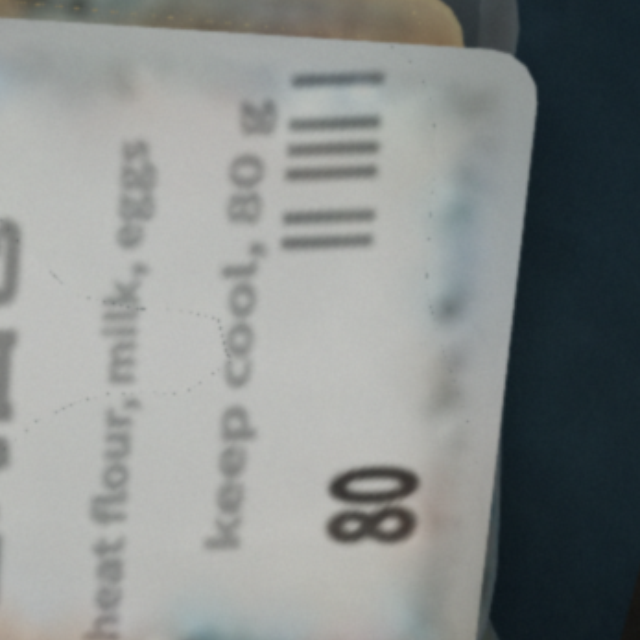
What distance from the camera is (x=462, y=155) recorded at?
0.333ft

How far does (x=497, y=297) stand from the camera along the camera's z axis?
0.103m

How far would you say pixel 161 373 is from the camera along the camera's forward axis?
0.325 feet

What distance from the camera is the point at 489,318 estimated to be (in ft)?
0.336

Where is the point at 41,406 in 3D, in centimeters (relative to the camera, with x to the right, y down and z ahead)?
(-2.9, 0.9, 9.8)

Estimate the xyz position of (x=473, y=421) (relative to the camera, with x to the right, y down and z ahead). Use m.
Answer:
(0.016, 0.010, 0.103)

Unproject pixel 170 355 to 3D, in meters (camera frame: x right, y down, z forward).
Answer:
(-0.015, 0.004, 0.099)

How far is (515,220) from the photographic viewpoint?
0.336 ft

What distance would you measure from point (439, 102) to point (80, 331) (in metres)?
0.043

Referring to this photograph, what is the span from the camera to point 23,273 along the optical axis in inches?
3.82

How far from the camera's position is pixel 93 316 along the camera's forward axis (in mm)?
98

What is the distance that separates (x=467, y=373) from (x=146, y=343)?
33 millimetres

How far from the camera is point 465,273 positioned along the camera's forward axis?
10.2 cm

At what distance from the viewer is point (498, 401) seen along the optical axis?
0.103 m
